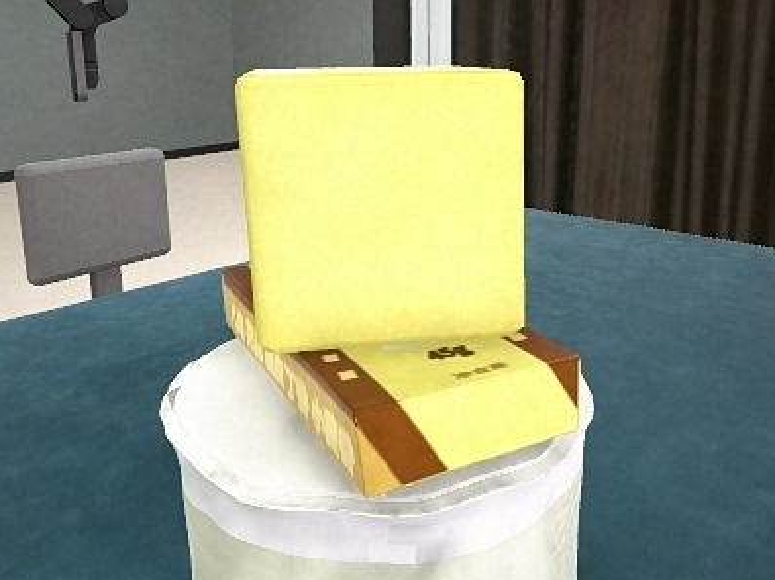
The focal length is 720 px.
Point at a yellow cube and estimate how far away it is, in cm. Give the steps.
Location: (422, 153)
Opposite edges: (245, 211), (523, 204)
Size in the image = √((523 − 245)² + (211 − 204)²) = 278 px
True size ≈ 7.0 cm
Distance from the camera = focal length × true size ÷ size in the image = 720 × 7.0 ÷ 278 = 18.1 cm
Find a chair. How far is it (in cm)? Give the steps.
Location: (112, 222)
Opposite edges: (21, 235), (168, 217)
Size in the image = √((168 − 21)² + (235 − 217)²) = 148 px
True size ≈ 25.1 cm
Distance from the camera = focal length × true size ÷ size in the image = 720 × 25.1 ÷ 148 = 122.1 cm
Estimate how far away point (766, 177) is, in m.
0.928
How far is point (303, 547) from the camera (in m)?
0.174
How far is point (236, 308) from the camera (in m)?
0.244
